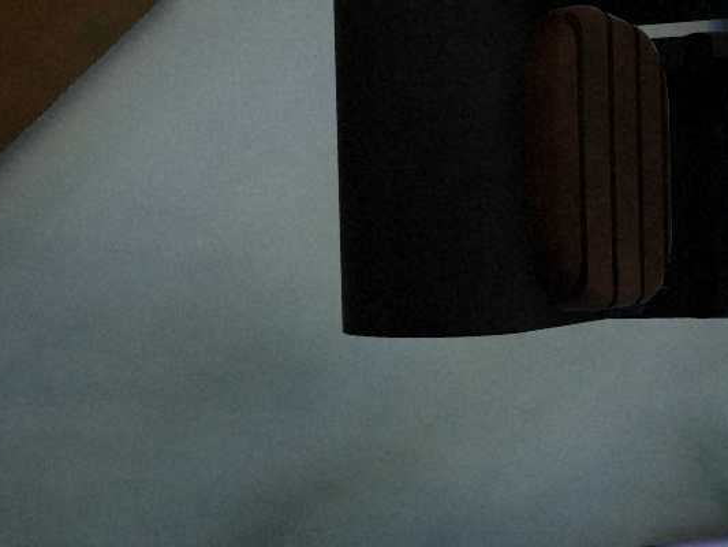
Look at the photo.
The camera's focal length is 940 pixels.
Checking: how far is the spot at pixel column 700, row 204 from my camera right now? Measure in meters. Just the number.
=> 0.070
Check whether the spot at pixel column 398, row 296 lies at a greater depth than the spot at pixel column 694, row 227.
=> Nope
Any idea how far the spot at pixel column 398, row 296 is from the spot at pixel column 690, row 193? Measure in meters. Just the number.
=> 0.031
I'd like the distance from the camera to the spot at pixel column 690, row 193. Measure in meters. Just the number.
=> 0.071
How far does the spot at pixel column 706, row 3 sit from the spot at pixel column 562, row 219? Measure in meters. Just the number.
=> 0.034
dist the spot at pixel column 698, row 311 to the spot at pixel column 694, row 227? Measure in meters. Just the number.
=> 0.006
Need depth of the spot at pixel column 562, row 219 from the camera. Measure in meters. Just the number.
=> 0.051
